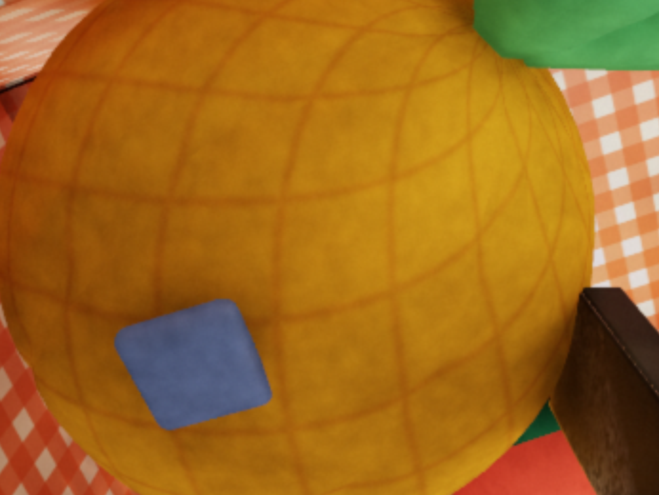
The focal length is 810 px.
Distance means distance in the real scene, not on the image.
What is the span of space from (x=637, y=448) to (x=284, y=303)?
0.148 feet

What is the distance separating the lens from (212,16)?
10.5 cm

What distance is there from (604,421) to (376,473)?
0.030m

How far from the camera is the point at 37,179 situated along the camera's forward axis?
10.8 centimetres

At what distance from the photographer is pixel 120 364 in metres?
0.103

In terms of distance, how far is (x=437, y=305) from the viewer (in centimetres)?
10.1

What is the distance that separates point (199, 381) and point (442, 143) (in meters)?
0.042

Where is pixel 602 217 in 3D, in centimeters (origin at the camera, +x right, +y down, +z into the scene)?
(7.3, -0.8, 22.7)

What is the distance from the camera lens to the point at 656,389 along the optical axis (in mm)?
97

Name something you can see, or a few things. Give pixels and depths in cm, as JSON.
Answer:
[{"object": "orange plush pineapple", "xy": [328, 259], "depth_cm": 9.7}]

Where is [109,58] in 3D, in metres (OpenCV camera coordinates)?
(-0.030, -0.026, 0.107)

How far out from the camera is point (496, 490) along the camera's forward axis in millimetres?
177

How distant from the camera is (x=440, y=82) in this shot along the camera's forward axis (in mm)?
104

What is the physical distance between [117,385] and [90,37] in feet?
0.161

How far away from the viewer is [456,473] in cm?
11.6
